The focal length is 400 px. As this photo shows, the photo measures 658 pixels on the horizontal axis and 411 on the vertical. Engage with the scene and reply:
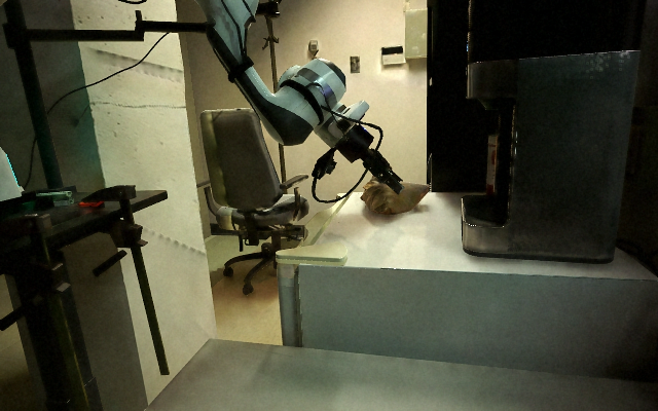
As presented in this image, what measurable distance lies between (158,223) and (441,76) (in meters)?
1.04

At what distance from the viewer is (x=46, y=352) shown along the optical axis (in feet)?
2.40

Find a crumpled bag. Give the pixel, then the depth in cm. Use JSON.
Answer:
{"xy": [376, 201], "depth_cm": 84.3}

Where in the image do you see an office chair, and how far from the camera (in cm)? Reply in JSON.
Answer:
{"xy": [240, 162], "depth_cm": 201.0}

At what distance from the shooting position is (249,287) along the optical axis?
92.06 inches

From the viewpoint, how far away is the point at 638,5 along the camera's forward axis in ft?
1.50

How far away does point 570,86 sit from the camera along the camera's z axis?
1.624 ft

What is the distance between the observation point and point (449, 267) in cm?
55.6

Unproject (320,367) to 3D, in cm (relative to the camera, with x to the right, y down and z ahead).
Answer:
(-1.2, 23.0, 56.5)

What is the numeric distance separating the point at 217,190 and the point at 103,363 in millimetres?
1023

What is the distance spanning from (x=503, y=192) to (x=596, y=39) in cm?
30.4

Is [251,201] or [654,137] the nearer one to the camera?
[654,137]

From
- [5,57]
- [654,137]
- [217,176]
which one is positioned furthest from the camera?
[217,176]

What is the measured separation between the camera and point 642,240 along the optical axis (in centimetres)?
64.4

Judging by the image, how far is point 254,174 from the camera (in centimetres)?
202.4

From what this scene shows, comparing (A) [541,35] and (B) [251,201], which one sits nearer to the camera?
(A) [541,35]

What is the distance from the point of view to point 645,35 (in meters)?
0.64

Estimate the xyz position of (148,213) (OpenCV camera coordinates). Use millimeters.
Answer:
(-608, 26, 1343)

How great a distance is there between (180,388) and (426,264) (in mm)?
377
